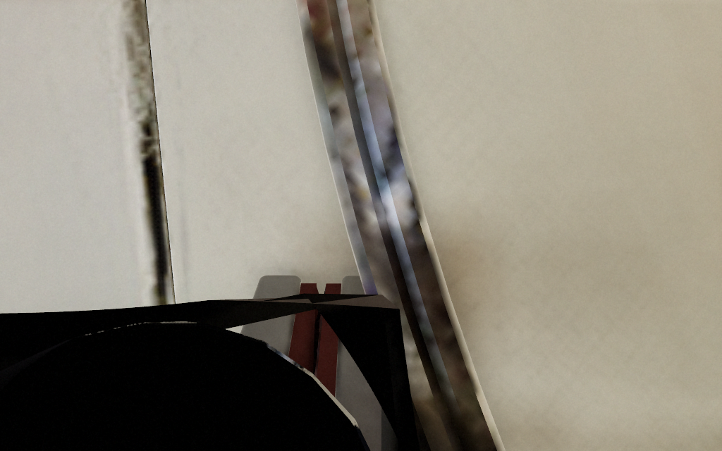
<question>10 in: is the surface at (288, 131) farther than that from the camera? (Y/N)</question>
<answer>N</answer>
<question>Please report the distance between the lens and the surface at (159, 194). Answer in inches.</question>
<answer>4.3 in</answer>
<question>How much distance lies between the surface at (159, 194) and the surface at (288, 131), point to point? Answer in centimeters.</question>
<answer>2.3 cm</answer>
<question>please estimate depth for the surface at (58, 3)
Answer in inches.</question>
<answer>4.4 in</answer>
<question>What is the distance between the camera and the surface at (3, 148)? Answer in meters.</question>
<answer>0.110 m</answer>
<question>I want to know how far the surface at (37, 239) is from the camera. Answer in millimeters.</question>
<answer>110 mm</answer>
